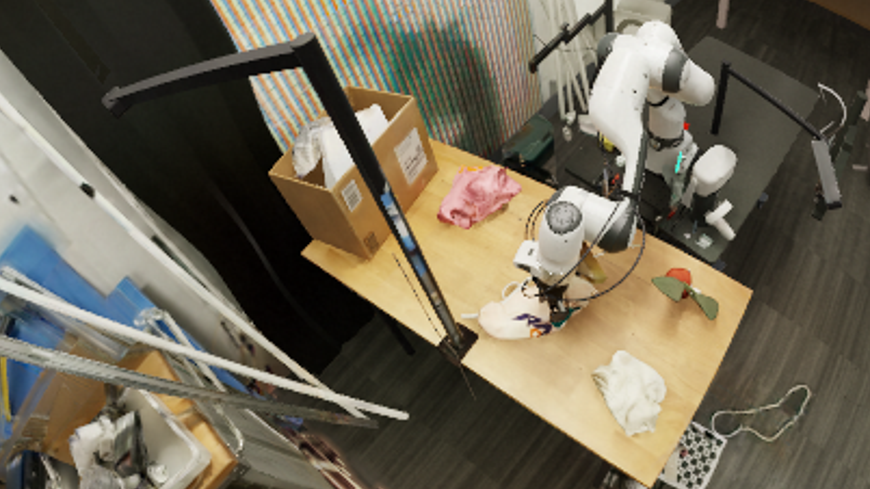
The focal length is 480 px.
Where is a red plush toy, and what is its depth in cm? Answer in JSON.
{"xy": [676, 291], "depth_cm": 101.5}
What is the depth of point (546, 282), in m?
0.973
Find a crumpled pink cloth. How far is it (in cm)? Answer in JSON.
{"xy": [494, 184], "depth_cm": 133.1}
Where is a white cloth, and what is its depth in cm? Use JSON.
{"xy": [617, 384], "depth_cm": 102.8}
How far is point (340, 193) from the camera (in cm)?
118.1
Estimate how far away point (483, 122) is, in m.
2.235
